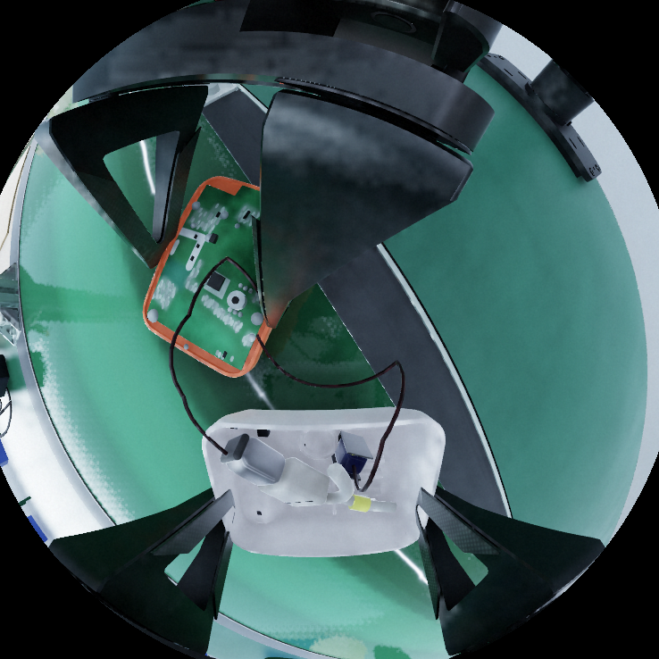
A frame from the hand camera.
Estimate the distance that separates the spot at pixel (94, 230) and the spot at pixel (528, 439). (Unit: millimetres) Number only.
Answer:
384
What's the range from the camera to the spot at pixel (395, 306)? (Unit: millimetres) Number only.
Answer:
125
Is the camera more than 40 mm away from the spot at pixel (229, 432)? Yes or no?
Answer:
Yes
